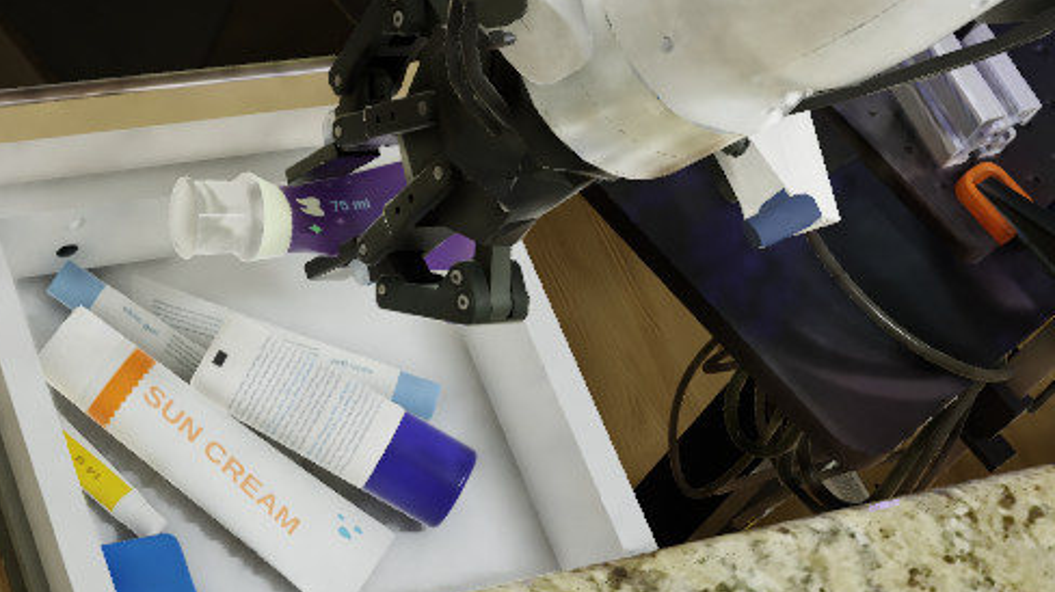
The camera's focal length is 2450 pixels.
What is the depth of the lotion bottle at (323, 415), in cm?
100.0
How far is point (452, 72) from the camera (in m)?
0.80
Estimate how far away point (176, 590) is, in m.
0.95
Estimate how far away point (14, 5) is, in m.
1.80
